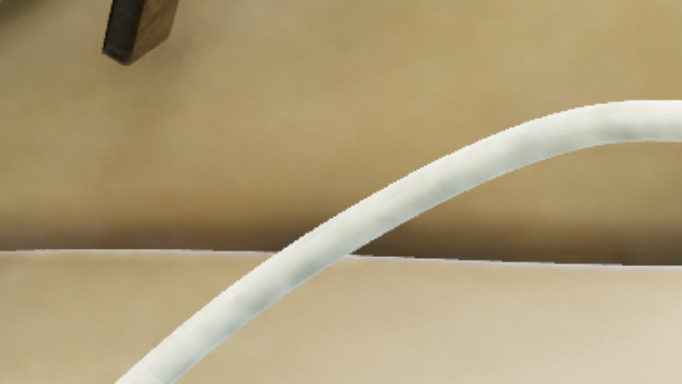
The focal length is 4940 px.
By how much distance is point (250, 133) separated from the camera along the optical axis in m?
1.150

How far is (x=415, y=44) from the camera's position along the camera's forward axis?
1.161 metres

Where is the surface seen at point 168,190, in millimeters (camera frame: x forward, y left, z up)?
(1141, 40, 0)

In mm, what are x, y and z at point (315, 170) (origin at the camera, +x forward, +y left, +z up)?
(1137, 6, 5)

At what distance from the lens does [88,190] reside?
3.761 feet

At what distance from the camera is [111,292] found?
110.8 cm

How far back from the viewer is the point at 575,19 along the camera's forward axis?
115.7 cm

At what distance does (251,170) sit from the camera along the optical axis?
114.1 cm

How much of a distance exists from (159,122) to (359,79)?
4.8 cm

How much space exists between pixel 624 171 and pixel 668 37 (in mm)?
43

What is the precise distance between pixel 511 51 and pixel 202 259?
3.62 inches

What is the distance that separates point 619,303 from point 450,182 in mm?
267

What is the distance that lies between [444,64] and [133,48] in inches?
2.86

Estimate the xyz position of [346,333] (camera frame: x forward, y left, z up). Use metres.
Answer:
(1.078, -0.001, -0.031)

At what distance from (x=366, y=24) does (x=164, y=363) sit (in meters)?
0.336

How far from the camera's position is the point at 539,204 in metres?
1.118

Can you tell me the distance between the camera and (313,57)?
3.823ft

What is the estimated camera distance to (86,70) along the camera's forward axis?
1181 millimetres
